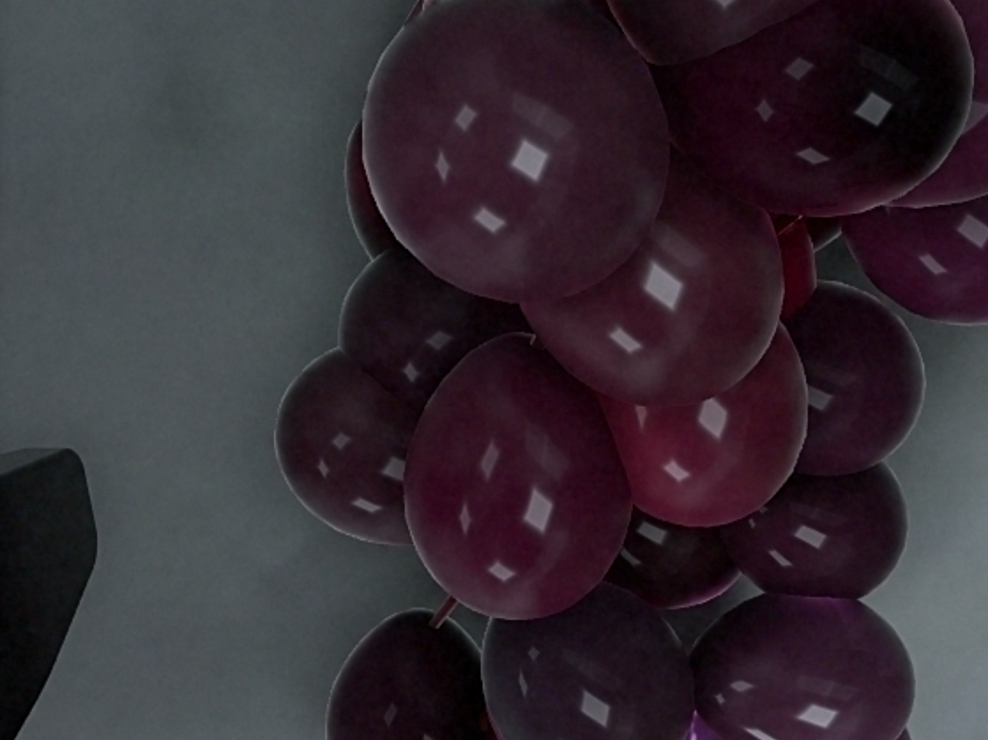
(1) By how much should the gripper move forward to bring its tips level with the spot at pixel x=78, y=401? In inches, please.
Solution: 0.9 in.
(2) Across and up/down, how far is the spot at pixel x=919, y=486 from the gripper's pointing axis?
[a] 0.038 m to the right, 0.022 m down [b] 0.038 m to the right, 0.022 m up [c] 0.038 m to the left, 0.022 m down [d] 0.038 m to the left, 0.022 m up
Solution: a
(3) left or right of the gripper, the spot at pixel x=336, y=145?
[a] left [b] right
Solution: a
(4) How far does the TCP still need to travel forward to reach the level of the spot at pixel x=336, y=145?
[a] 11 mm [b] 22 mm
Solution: b
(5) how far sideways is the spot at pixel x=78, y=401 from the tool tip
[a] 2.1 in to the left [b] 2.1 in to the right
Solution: a
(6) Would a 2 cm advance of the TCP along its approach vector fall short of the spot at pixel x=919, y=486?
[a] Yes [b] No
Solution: a
